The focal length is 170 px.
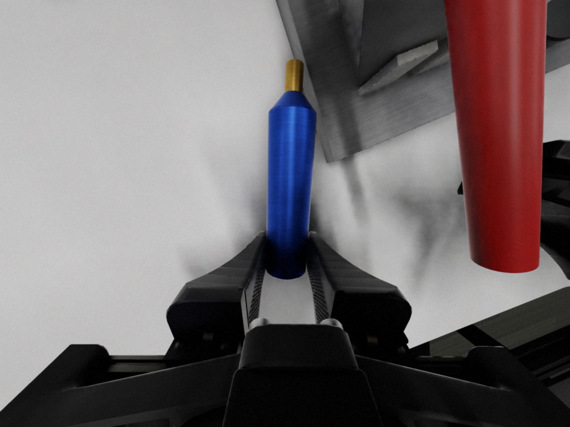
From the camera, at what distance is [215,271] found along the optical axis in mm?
68

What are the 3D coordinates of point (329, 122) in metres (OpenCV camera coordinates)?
(0.027, -0.056, 0.102)

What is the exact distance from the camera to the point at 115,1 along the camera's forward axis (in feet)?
0.28

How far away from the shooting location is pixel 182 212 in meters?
0.11

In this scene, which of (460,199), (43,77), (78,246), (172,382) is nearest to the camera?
(172,382)

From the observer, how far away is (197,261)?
12.3 centimetres

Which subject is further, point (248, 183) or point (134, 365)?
point (248, 183)

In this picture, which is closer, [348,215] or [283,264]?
[283,264]

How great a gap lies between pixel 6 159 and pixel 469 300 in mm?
382

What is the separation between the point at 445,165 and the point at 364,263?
104 millimetres

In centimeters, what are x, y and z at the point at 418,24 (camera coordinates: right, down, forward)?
(4.4, -6.2, 5.4)

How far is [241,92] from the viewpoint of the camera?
0.341ft

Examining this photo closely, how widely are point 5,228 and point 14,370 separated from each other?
4.31 inches

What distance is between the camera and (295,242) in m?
0.10

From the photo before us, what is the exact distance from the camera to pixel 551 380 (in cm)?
26.1

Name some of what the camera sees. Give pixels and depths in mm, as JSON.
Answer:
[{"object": "blue cylinder", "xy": [285, 265], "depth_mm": 102}]

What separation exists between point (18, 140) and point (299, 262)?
17.4cm

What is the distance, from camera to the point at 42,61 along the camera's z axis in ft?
0.29
